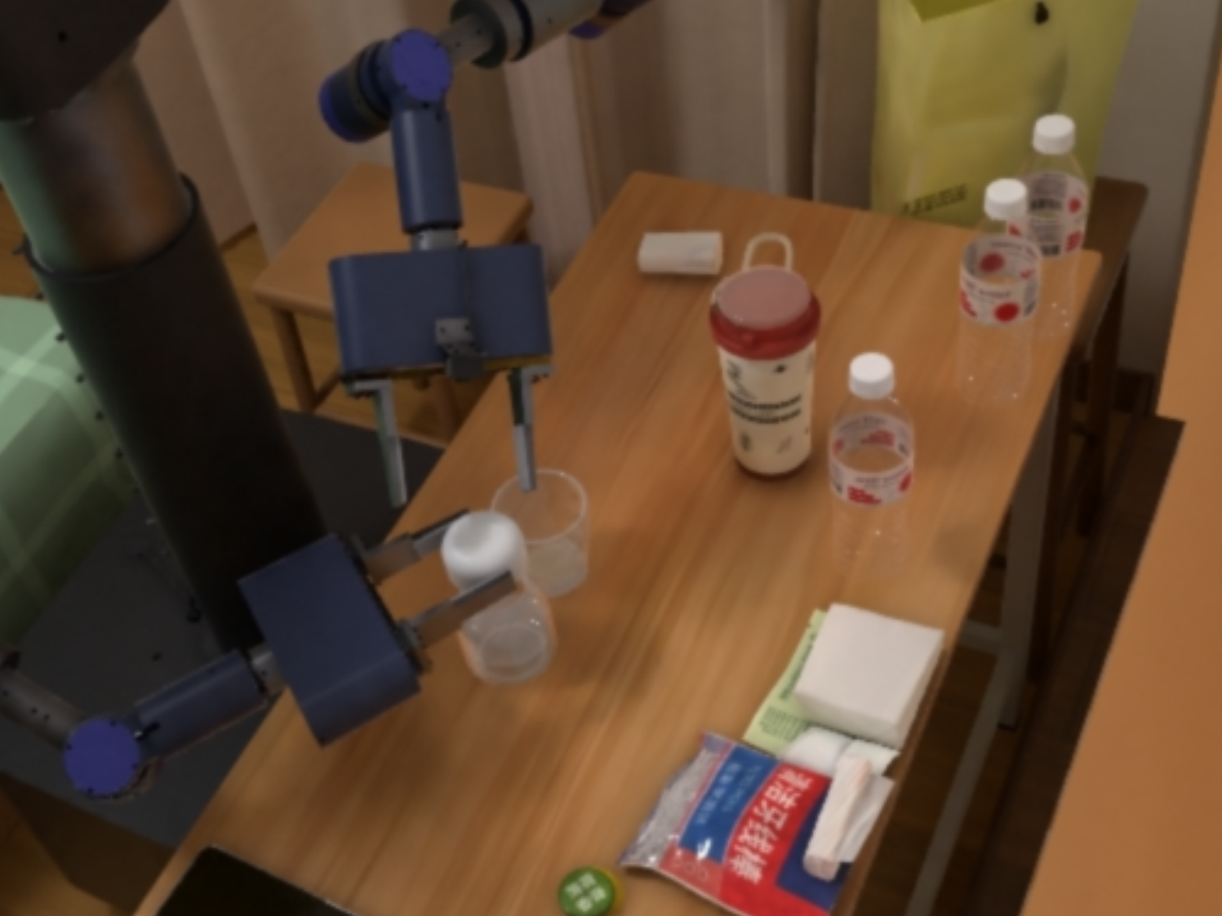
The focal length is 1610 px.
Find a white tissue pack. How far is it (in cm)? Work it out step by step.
Location: (855, 652)
Edge pixels: (845, 732), (884, 616)
Size in the image = sqrt((884 - 845)**2 + (732 - 616)**2) = 122 px
True size ~ 9.5 cm
Depth = focal length * true size / size in the image = 1610 * 9.5 / 122 = 125.4 cm
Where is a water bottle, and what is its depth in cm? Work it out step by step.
Location: (860, 505)
Edge pixels: (830, 482), (913, 482)
Size in the image = 913 - 830 = 83 px
True size ~ 6.0 cm
Depth = focal length * true size / size in the image = 1610 * 6.0 / 83 = 116.4 cm
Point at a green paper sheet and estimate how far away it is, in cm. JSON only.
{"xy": [782, 728], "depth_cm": 120.5}
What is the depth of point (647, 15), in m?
2.206
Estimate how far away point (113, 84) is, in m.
1.260
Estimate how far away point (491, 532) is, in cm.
119.4
